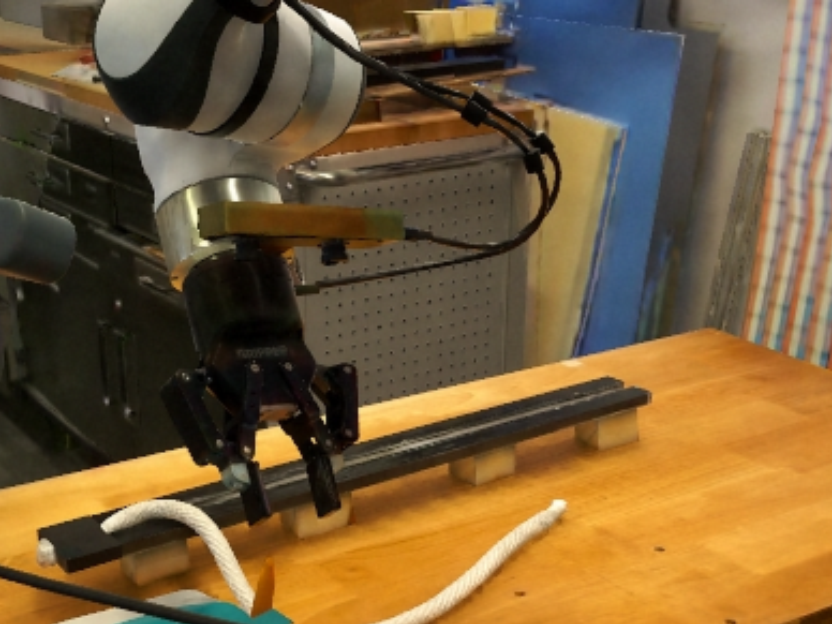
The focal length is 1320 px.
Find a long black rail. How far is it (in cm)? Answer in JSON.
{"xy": [481, 453], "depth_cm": 131.2}
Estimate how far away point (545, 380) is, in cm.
163.1
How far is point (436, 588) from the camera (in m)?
1.154
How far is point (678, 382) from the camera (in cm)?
161.9
